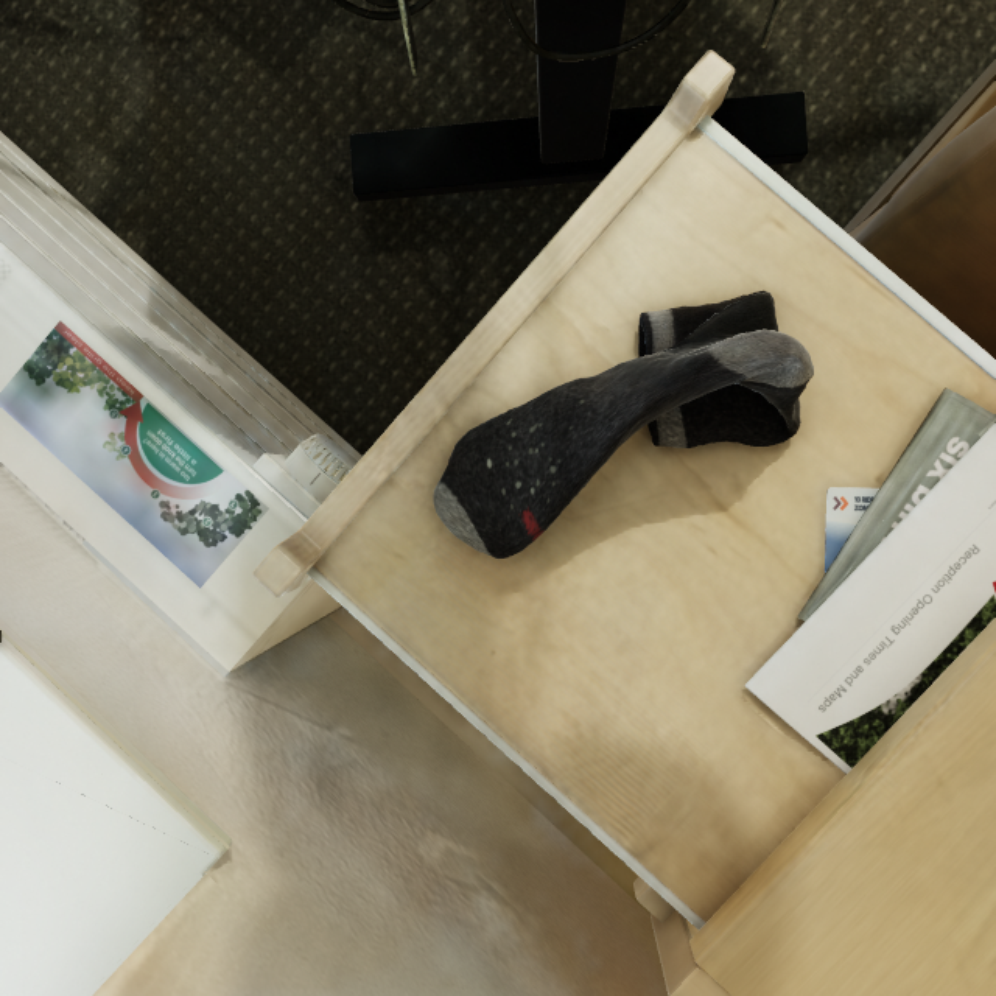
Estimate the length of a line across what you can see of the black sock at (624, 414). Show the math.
Physical span ≈ 20.4 cm
Opposite edges: (434, 494), (799, 341)
Apparent span = sqrt((799 - 434)^2 + (494 - 341)^2) = 396 px
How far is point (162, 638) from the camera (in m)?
0.56
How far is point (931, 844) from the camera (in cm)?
42.3
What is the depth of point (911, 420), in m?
0.46
